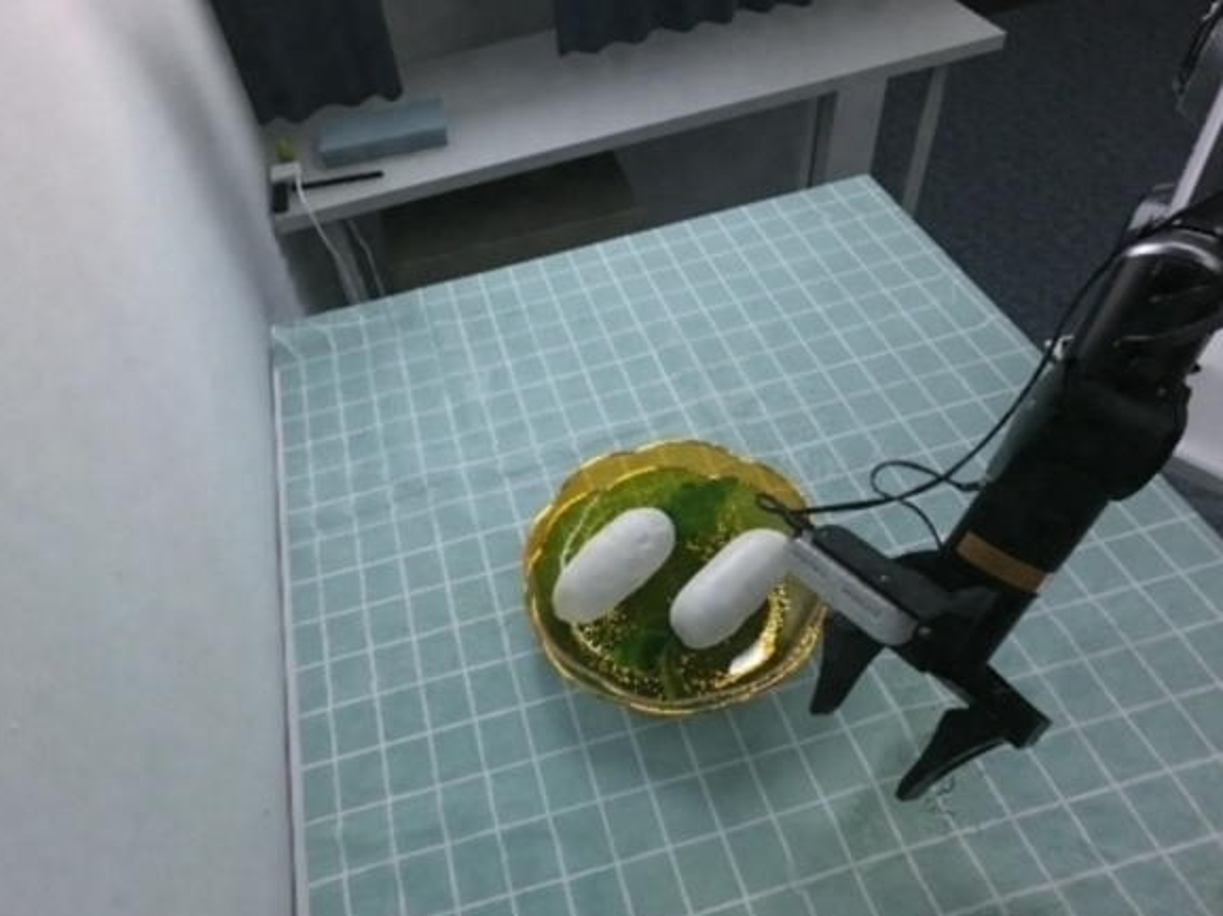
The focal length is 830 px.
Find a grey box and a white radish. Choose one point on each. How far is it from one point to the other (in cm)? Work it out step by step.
Grey box: at (375, 130), depth ≈ 133.9 cm
White radish: at (648, 529), depth ≈ 69.4 cm
Offset across the image ≈ 74.3 cm
Depth offset = 133.9 − 69.4 = 64.5 cm
Distance = √(offset across the image² + depth offset²) = √(74.3² + 64.5²) = 98.4 cm
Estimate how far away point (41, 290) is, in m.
0.49
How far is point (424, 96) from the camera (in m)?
1.46
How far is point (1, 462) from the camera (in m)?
0.40
